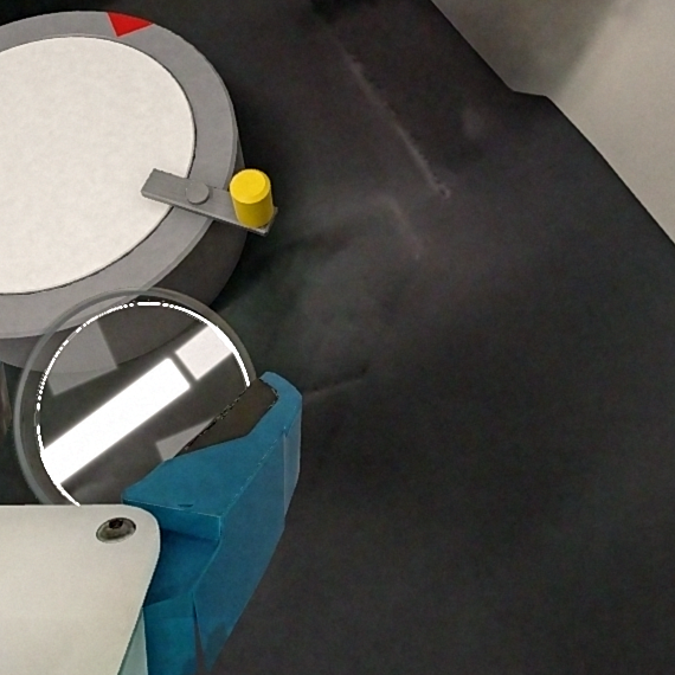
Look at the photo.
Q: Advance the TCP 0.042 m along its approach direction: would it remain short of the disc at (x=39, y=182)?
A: yes
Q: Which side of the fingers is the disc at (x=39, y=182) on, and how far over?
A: Best guess: 3.1 in left.
